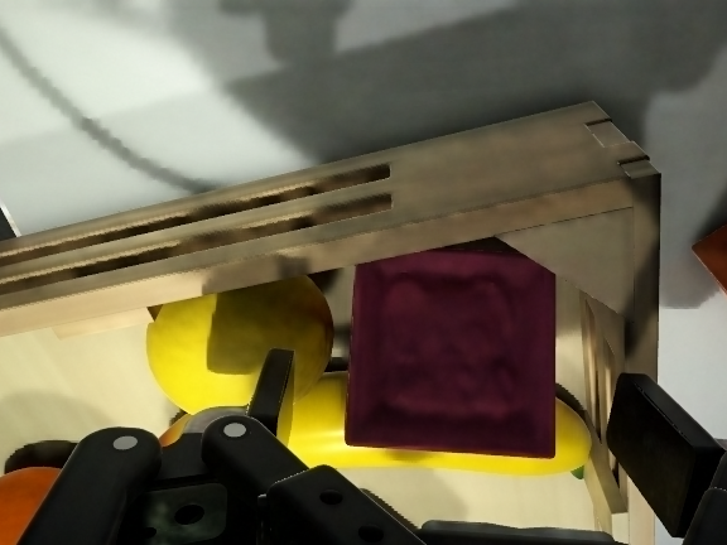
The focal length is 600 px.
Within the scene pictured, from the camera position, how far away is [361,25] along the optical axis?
0.17 meters

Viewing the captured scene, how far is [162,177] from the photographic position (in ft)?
0.65

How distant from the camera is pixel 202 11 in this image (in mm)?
171

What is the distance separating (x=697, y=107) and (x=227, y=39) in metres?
0.14

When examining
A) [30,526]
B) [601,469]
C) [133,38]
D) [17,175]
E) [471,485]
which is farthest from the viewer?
[471,485]

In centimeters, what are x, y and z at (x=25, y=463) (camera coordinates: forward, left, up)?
(27.4, 15.7, -8.9)

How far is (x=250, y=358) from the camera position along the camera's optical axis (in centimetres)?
16.9

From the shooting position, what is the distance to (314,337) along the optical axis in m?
0.18

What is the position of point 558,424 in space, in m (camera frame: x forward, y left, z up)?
(0.219, -0.070, -0.054)

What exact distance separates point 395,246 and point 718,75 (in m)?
0.11

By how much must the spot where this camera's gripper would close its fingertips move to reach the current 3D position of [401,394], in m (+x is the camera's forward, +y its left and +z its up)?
(-0.014, 0.013, -0.003)

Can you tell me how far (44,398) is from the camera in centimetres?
25.0

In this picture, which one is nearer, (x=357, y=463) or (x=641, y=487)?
(x=641, y=487)

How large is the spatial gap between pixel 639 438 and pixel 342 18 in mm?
135

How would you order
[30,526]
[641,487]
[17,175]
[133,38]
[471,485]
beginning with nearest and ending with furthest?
[30,526], [641,487], [133,38], [17,175], [471,485]

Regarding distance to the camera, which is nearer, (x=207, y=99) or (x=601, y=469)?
(x=207, y=99)

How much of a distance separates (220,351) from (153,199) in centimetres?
6.7

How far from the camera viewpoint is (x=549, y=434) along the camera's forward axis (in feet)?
0.51

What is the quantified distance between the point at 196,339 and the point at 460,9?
119mm

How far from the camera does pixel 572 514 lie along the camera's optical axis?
28.5 centimetres

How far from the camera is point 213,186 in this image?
0.658 feet

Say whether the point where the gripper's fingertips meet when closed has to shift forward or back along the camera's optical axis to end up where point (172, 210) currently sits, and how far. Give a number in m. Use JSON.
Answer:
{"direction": "forward", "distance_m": 0.024}

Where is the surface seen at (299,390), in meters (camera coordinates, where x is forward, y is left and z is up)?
(0.182, 0.019, -0.036)

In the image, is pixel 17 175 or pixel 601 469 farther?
pixel 601 469

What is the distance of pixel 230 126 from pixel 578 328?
14.3 cm

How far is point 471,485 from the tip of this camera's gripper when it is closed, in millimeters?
128

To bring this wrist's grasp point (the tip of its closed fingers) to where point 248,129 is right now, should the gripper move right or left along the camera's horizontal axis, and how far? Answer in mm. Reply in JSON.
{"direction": "left", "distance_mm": 60}
